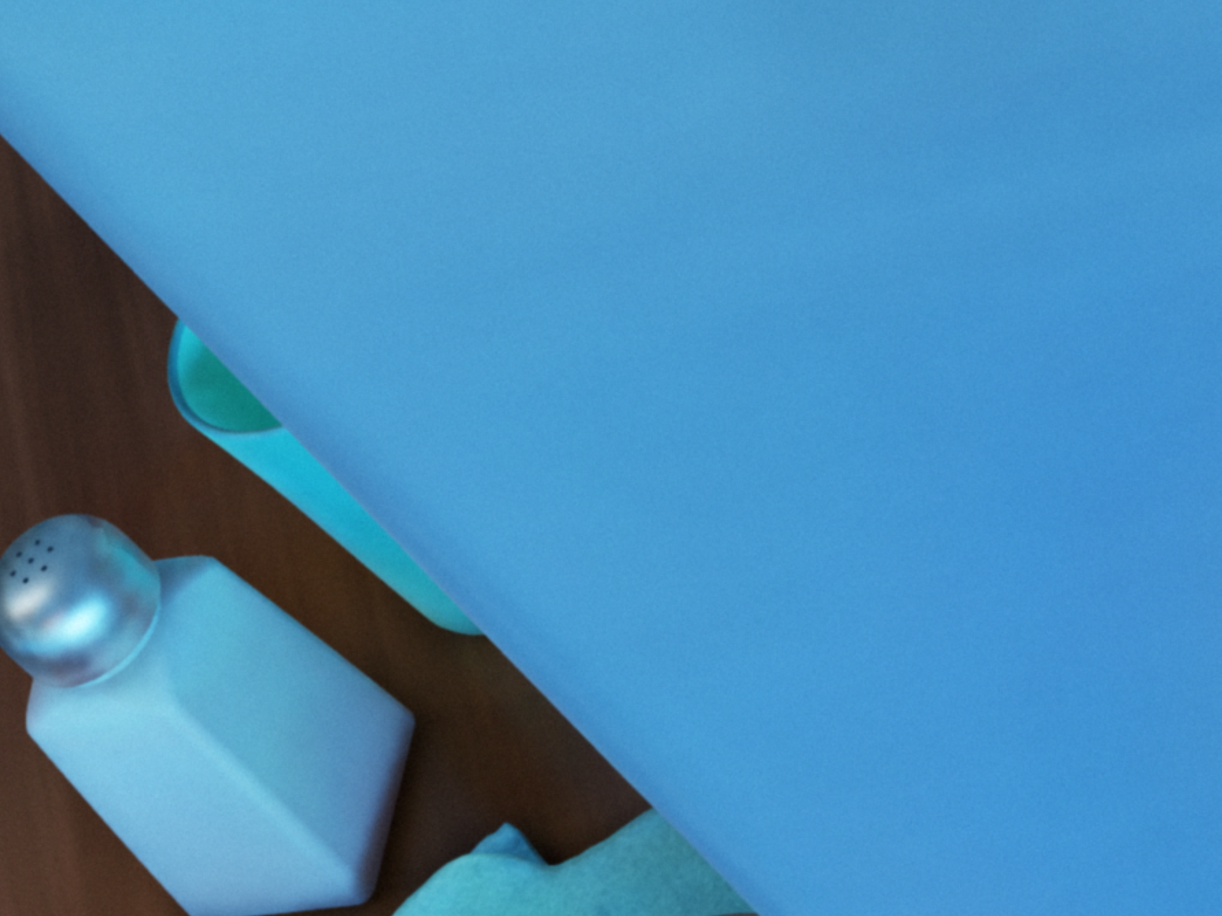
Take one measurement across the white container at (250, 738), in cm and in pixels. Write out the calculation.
Actual size ≈ 4.5 cm
Edges: (134, 854), (338, 653)
Apparent size = √((338 − 134)² + (854 − 653)²) = 286 px
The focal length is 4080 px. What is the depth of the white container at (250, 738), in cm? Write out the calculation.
Depth = focal length × actual size / apparent size = 4080 × 4.5 / 286 = 64.2 cm
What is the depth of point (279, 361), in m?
0.323
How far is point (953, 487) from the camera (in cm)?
34.9
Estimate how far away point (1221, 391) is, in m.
0.348
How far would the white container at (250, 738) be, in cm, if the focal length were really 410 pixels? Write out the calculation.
Depth = focal length × actual size / apparent size = 410 × 4.5 / 286 = 6.5 cm
